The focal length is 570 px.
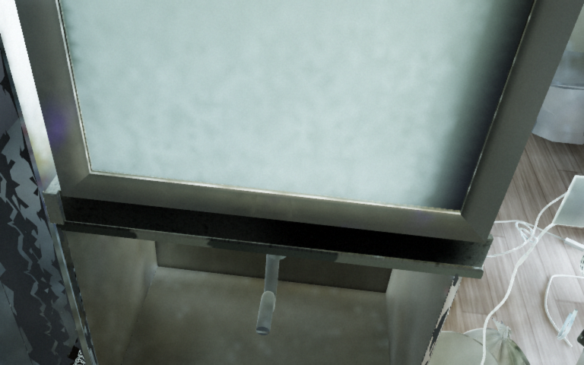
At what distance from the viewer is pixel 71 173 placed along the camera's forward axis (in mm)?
1075

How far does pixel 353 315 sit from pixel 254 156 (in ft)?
3.466

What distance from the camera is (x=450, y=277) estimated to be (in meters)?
1.197

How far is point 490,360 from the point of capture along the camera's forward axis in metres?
1.645

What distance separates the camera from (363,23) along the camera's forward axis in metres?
0.848

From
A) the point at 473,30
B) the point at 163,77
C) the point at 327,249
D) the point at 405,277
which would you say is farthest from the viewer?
the point at 405,277

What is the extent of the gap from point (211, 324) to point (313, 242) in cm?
83.3

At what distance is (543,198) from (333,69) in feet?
6.920

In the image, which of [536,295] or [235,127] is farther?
[536,295]

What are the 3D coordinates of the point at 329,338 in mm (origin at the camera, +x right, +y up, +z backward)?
(122, -505, -1833)

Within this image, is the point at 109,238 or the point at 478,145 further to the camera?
the point at 109,238

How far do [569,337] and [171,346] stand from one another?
1414mm

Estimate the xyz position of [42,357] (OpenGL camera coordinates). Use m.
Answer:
(-0.661, -0.462, -1.498)

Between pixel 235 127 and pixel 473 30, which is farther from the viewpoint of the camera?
pixel 235 127

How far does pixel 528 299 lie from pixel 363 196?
1429mm

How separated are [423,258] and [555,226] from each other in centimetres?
164.5

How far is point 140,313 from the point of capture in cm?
185.4

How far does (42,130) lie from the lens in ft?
3.557

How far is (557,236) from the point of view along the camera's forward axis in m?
2.462

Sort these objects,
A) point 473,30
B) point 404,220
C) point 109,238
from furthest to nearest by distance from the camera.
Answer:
point 109,238 → point 404,220 → point 473,30

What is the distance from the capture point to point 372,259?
1.162 meters

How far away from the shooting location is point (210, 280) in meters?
1.983

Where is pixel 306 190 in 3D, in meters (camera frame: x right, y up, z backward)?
(0.028, -0.015, -1.062)
